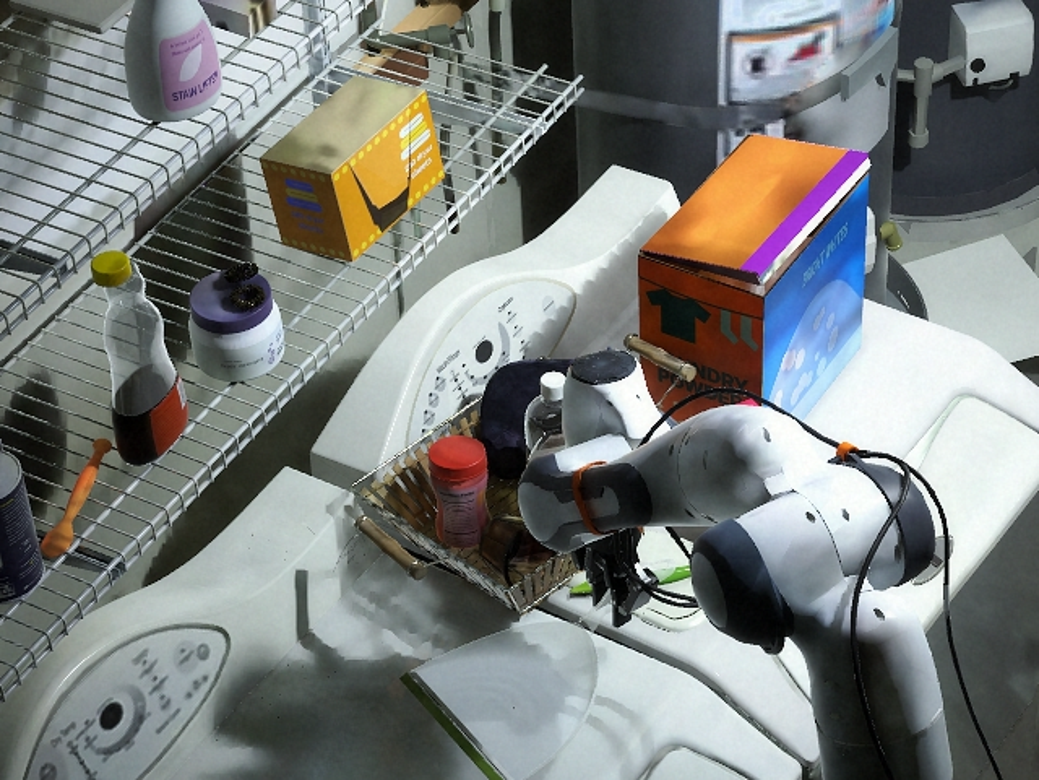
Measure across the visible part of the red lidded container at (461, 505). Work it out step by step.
Actual span ≈ 13.3 cm
Edge pixels: (455, 435), (466, 547)
Span in the image = √((466 - 455)² + (547 - 435)²) = 113 px
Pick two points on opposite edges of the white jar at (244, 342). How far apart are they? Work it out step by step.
Actual span ≈ 9.9 cm
Edge pixels: (193, 352), (283, 336)
Span in the image = √((283 - 193)² + (352 - 336)²) = 91 px
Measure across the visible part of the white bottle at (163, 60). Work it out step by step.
Actual span ≈ 9.4 cm
Edge pixels: (125, 60), (220, 60)
Span in the image = 220 - 125 = 95 px
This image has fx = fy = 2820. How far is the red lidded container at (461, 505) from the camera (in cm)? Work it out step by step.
Distance from the camera = focal length · actual span / span in the image = 2820 · 13.3 / 113 = 331.9 cm
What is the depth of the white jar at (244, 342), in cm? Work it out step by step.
Distance from the camera = focal length · actual span / span in the image = 2820 · 9.9 / 91 = 306.8 cm
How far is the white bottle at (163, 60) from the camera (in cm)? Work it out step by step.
Distance from the camera = focal length · actual span / span in the image = 2820 · 9.4 / 95 = 279.0 cm
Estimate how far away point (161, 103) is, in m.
2.762
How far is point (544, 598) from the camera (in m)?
3.230
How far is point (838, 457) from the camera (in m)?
2.484
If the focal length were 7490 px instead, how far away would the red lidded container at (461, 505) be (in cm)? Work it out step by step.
Distance from the camera = focal length · actual span / span in the image = 7490 · 13.3 / 113 = 881.6 cm
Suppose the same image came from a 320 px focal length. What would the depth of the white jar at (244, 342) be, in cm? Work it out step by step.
Distance from the camera = focal length · actual span / span in the image = 320 · 9.9 / 91 = 34.8 cm
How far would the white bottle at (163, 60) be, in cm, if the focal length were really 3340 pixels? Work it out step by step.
Distance from the camera = focal length · actual span / span in the image = 3340 · 9.4 / 95 = 330.5 cm
